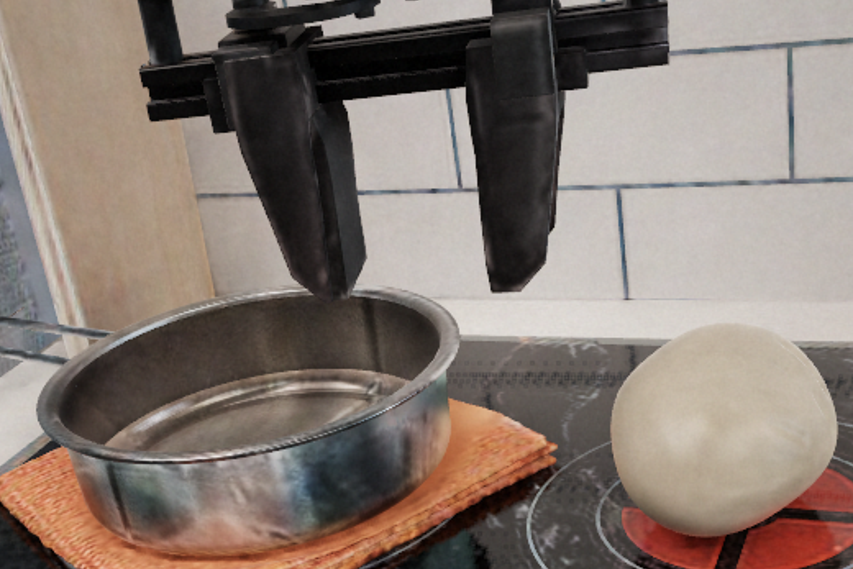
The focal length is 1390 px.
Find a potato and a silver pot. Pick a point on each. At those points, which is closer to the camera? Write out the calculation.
Potato: at (722, 446), depth ≈ 26.3 cm
Silver pot: at (169, 440), depth ≈ 36.1 cm
Depths: 26.3 < 36.1
Answer: potato
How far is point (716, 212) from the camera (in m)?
0.401
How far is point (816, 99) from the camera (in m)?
0.375
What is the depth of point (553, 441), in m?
0.338
